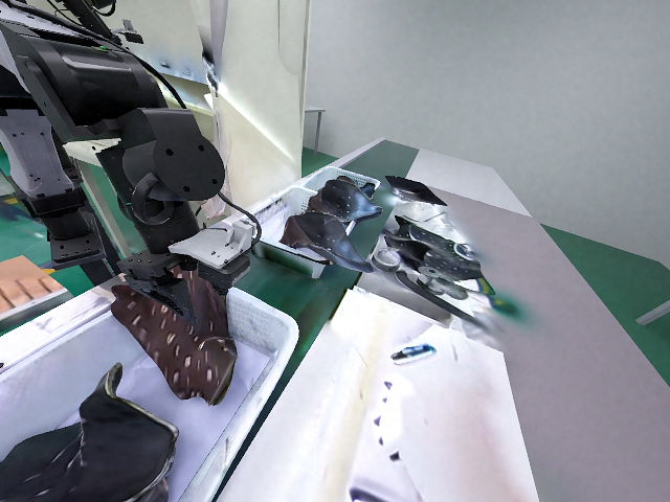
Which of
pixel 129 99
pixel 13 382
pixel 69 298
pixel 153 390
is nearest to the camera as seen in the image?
pixel 129 99

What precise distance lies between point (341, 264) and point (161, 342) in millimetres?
387

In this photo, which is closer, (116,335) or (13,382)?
(13,382)

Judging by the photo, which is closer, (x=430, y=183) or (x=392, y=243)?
(x=392, y=243)

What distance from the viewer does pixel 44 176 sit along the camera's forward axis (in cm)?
39.4

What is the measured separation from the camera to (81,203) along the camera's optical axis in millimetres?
485

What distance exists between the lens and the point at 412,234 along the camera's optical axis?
902mm

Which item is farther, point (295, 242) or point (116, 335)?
point (295, 242)

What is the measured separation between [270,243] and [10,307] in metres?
0.734

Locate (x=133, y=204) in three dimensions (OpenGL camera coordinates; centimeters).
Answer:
(-15.6, 3.6, -16.9)

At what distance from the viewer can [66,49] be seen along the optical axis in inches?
6.61

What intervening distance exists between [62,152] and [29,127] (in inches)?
24.22

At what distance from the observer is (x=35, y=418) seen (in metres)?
0.297

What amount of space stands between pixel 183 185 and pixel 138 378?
0.400 metres

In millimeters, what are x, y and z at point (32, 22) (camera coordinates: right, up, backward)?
(-256, 194, -185)

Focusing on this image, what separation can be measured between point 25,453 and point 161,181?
0.407 meters

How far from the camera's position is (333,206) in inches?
32.59

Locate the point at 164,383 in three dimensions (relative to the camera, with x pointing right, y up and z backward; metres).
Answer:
(-0.295, -0.229, -0.379)

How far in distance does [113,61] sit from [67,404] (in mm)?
462

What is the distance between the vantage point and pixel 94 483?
255 mm

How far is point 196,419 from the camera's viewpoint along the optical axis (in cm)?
34.9

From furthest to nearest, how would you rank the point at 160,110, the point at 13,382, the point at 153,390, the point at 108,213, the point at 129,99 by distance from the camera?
1. the point at 108,213
2. the point at 153,390
3. the point at 13,382
4. the point at 129,99
5. the point at 160,110

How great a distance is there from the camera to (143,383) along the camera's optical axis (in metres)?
0.374
